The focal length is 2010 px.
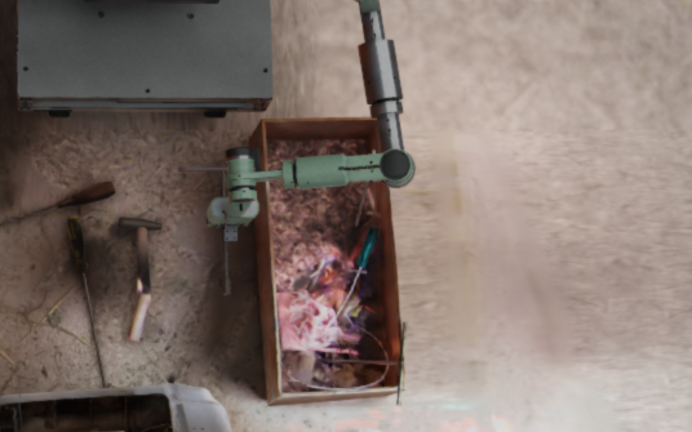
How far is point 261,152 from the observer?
173.34 inches

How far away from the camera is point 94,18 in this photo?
421.0 cm

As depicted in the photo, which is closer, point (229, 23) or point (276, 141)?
point (229, 23)

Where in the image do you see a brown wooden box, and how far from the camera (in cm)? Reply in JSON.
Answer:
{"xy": [270, 369], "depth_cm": 440.7}

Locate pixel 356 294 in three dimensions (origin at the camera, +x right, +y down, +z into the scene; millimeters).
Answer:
(25, 176, 4489)

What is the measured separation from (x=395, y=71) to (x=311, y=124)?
1.538 feet

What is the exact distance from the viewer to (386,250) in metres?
4.43

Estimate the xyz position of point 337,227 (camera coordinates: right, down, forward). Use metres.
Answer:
(-0.019, 0.026, 4.509)

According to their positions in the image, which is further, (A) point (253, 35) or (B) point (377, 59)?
(A) point (253, 35)

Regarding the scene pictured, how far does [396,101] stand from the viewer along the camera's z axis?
4.00 meters

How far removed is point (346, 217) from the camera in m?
4.52

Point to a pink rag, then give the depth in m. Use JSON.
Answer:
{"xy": [315, 334], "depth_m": 4.381}

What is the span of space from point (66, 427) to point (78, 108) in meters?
0.68

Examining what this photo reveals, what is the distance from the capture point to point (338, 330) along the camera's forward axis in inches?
173.96

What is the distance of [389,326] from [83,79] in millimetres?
876

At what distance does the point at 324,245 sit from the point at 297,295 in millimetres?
153

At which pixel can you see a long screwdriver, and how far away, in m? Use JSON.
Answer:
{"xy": [72, 228], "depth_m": 4.466}

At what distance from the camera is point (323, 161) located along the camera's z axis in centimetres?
393.3

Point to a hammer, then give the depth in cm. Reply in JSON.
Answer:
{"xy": [134, 328], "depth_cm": 445.0}

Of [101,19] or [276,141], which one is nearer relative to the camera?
[101,19]

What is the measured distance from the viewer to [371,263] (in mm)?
4477
